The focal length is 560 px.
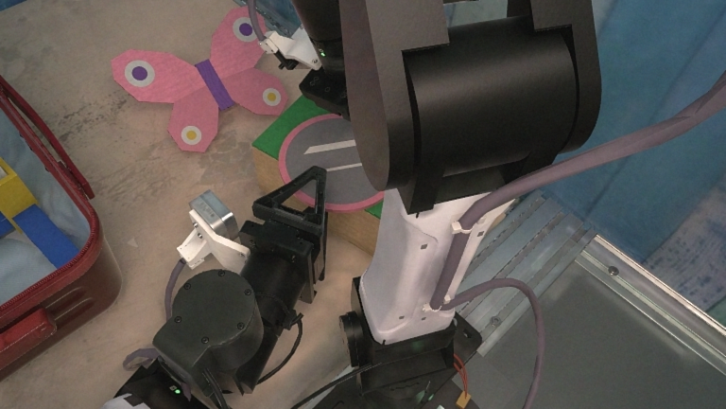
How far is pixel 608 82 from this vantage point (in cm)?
53.7

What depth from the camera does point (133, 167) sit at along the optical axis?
2.230 feet

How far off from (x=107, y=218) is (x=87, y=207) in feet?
0.478

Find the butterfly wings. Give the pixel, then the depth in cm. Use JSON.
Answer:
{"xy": [135, 77], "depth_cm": 67.9}

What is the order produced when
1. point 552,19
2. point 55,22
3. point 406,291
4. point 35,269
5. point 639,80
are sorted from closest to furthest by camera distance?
point 552,19, point 406,291, point 639,80, point 35,269, point 55,22

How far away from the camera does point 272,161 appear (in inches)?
23.77

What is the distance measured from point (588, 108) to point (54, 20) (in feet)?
2.749

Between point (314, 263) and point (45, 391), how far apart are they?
28.9cm

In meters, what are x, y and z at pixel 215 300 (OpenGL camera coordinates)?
(-0.102, -0.066, -0.387)

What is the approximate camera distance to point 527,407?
0.514m

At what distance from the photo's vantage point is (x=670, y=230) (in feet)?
1.916

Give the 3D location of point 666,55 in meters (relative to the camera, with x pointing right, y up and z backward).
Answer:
(0.260, 0.127, -0.479)

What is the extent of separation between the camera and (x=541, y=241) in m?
0.654

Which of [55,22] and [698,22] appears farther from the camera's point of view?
[55,22]

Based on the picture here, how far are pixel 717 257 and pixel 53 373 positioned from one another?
0.662m

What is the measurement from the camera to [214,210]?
50.6 centimetres

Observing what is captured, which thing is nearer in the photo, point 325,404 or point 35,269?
point 325,404

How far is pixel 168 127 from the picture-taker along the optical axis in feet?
2.243
